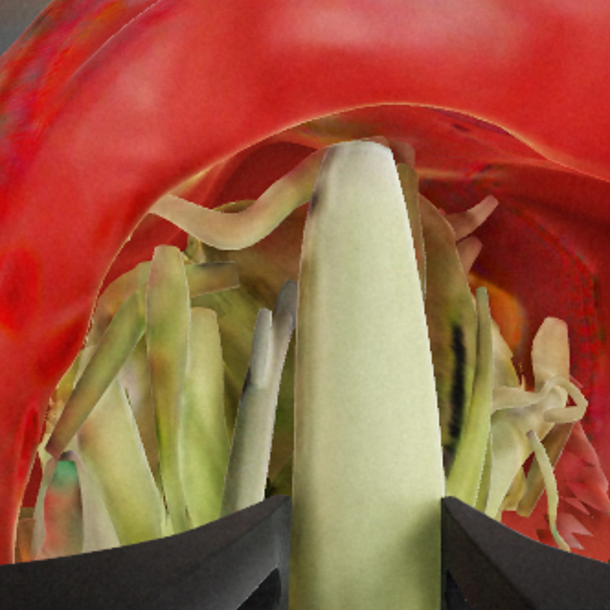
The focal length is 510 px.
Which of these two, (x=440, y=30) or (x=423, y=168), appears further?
(x=423, y=168)

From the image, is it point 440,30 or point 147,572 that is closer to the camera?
point 147,572

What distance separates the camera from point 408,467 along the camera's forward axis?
0.082 meters

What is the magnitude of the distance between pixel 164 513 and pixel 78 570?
0.094m

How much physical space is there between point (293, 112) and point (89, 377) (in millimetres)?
84

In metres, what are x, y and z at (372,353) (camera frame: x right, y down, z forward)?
(0.011, 0.008, 0.088)

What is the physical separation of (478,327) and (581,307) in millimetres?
74

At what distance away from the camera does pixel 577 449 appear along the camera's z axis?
6.98 inches

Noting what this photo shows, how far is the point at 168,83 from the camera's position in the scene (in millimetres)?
108

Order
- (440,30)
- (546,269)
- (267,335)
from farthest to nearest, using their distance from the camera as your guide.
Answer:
(546,269), (267,335), (440,30)

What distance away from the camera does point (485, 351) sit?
14.8cm

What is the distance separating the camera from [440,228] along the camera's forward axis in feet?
0.556

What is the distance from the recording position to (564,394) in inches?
6.65

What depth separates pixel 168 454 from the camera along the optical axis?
12.7 cm

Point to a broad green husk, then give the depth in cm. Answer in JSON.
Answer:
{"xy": [338, 607], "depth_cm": 7.6}

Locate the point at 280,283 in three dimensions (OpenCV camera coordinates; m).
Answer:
(-0.008, -0.006, 0.156)

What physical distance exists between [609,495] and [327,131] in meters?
0.188

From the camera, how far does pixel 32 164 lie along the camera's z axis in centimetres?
9.7
